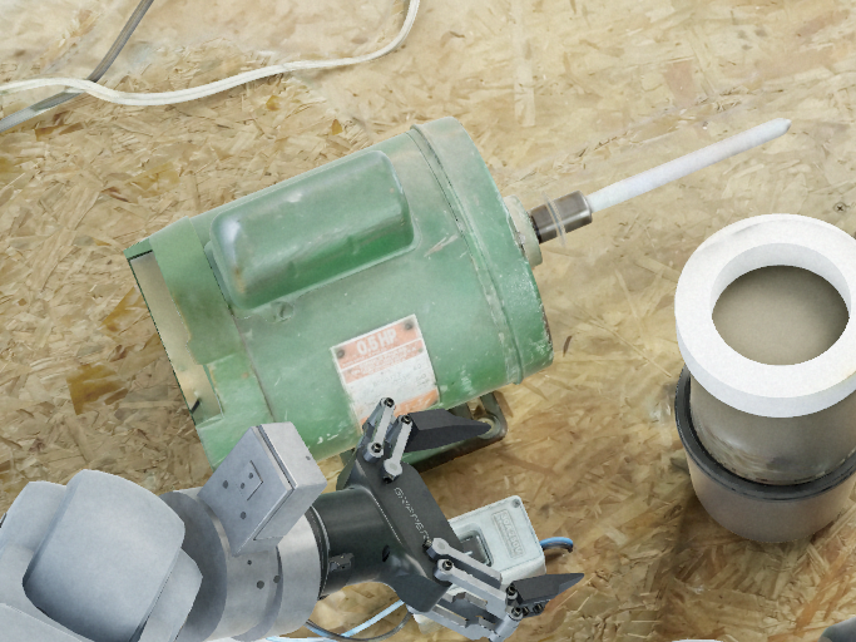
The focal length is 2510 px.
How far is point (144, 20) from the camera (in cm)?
173.9
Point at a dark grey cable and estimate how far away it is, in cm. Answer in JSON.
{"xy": [139, 14], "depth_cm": 171.1}
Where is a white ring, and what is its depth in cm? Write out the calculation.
Location: (802, 233)
Endpoints: (780, 214), (780, 417)
Span in pixels = 417 − 214 = 203 px
True span ≈ 11.7 cm
Distance = focal length × true span ÷ span in pixels = 2510 × 11.7 ÷ 203 = 144.7 cm
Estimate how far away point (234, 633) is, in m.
1.22
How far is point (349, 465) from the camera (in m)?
1.32
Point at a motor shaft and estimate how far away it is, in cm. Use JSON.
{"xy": [554, 215], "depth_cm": 152.3}
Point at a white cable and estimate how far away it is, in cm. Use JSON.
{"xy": [199, 90], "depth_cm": 168.7}
